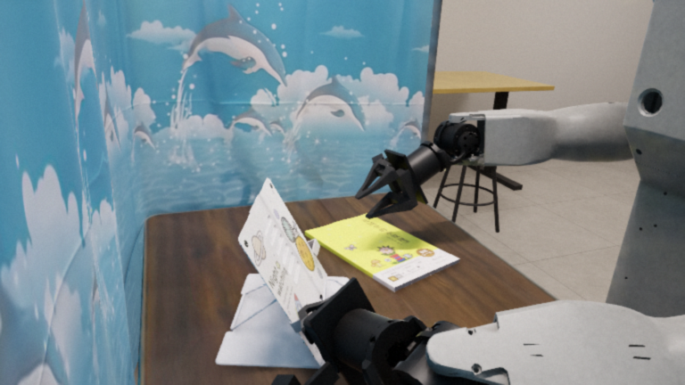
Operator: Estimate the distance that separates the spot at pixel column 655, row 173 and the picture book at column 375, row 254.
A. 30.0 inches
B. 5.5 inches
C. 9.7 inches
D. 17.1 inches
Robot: D
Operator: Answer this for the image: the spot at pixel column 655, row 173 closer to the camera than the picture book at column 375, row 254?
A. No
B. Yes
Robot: B
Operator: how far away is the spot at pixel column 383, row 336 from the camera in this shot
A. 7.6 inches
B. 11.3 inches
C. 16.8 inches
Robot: C
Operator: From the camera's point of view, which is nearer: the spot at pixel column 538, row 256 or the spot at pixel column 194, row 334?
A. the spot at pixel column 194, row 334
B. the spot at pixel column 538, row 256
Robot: A
